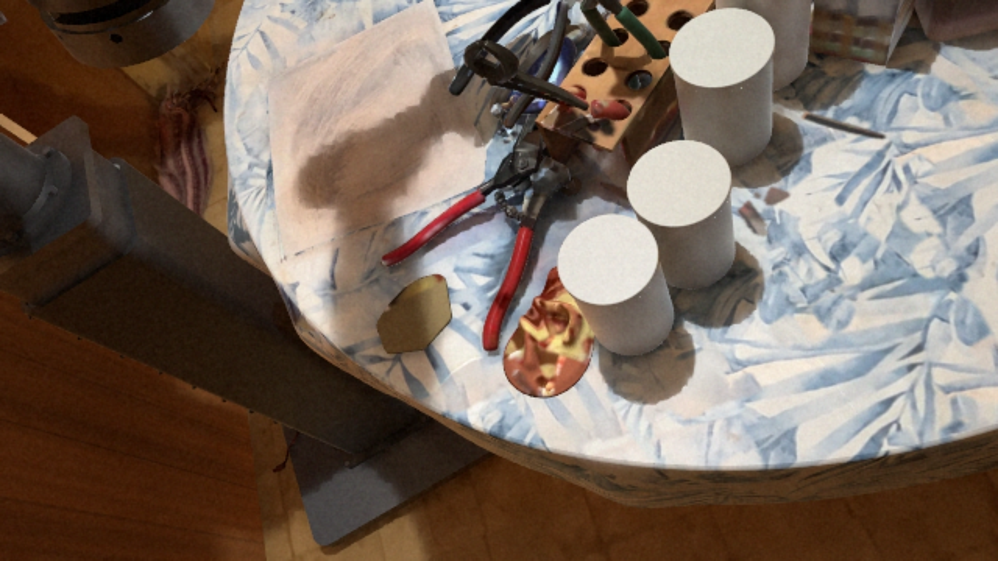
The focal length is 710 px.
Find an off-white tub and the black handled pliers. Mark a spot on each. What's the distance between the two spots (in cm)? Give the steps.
Off-white tub: at (707, 55), depth ≈ 55.3 cm
Black handled pliers: at (557, 41), depth ≈ 67.5 cm
Gap across the image ≈ 11.9 cm
Depth gap = 67.5 − 55.3 = 12.2 cm
Straight-line distance = √(gap across the image² + depth gap²) = √(11.9² + 12.2²) = 17.0 cm
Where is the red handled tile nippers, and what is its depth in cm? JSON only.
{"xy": [530, 155], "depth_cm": 66.3}
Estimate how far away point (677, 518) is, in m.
1.236
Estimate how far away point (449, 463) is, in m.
1.361
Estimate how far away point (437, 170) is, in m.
0.739
